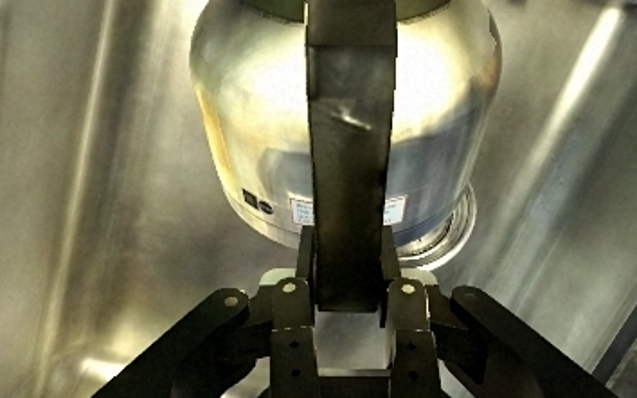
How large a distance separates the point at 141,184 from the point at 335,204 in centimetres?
29.0

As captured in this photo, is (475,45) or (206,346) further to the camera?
(475,45)

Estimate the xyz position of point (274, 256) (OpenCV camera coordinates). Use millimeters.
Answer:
(-40, 52, 422)

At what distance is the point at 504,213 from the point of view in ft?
1.312

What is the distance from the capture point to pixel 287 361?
11.7 cm

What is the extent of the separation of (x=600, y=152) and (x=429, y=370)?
0.991ft

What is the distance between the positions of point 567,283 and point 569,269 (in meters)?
0.011

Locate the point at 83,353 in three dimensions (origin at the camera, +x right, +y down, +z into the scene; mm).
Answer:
(-227, 149, 456)

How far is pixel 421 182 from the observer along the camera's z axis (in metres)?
0.211

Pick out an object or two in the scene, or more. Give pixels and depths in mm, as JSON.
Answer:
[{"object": "metal container", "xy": [339, 87], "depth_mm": 120}]

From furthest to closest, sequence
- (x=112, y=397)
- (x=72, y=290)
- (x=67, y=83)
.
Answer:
(x=72, y=290), (x=67, y=83), (x=112, y=397)

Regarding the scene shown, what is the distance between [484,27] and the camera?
201 mm

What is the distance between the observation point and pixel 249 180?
0.225 meters

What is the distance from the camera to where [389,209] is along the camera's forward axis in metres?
0.218

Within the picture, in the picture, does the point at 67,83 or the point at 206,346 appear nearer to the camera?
the point at 206,346

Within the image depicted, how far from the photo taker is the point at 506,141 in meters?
0.376

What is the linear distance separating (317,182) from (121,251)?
33.0 cm

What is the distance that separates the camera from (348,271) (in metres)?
0.173
